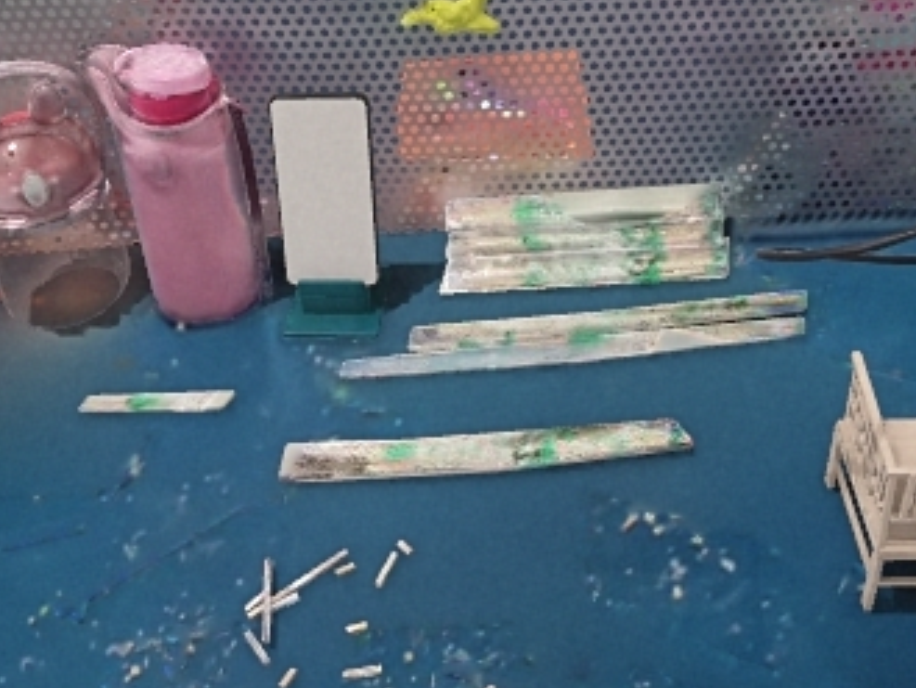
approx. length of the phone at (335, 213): 6 inches
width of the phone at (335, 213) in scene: 3 inches
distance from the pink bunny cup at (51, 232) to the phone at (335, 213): 8 inches
